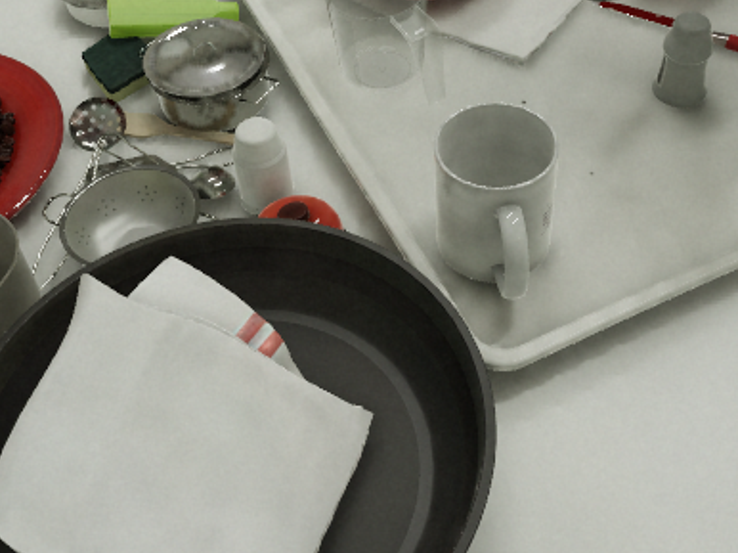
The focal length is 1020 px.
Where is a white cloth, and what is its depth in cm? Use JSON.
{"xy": [129, 439], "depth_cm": 53.4}
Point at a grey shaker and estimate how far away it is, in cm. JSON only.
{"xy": [681, 69], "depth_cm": 79.9}
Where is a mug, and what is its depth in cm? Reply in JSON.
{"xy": [488, 159], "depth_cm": 72.9}
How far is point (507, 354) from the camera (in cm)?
63.5
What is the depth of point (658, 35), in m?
0.89
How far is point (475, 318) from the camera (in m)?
0.69
